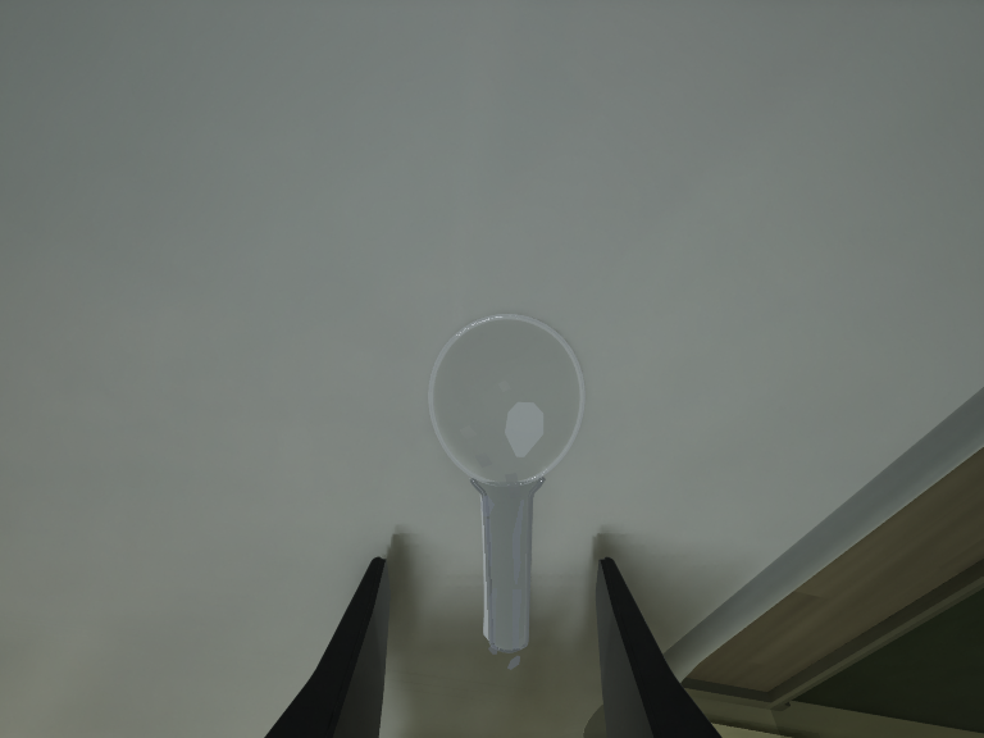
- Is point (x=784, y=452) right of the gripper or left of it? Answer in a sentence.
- The side of the gripper that point (x=784, y=452) is on is the right.
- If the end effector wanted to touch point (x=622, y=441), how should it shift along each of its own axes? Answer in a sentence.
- The hand-frame displacement from the fingertips to point (x=622, y=441) is 2.7 cm to the right, 3.1 cm up and 0.6 cm forward.
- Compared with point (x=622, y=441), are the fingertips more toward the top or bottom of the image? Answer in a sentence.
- The fingertips are closer to the bottom edge than point (x=622, y=441).
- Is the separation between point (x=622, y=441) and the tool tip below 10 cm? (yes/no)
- Yes.
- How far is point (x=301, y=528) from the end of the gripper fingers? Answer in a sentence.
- Distance from the claw tips to point (x=301, y=528) is estimated at 4.8 cm.
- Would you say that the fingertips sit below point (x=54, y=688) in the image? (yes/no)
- No.
